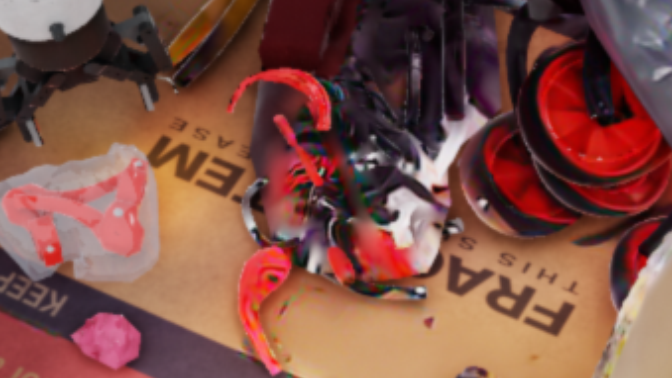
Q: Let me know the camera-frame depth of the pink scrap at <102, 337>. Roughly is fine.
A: ~1.7 meters
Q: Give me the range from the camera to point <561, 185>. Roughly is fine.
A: ~1.7 meters
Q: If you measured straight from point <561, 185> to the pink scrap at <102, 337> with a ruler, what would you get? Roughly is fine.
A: ~0.4 meters
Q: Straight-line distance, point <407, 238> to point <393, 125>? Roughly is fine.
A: ~0.1 meters
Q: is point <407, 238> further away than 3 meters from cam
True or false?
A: false
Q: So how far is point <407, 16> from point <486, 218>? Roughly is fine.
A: ~0.2 meters
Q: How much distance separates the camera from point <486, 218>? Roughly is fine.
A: ~1.7 meters
